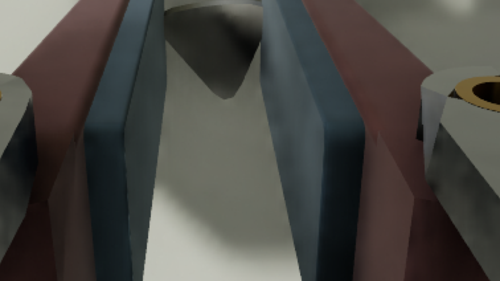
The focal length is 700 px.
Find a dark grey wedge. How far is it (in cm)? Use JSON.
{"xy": [212, 35], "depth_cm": 10.6}
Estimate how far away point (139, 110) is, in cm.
6.5
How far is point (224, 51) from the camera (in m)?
0.108
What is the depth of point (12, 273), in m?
0.041
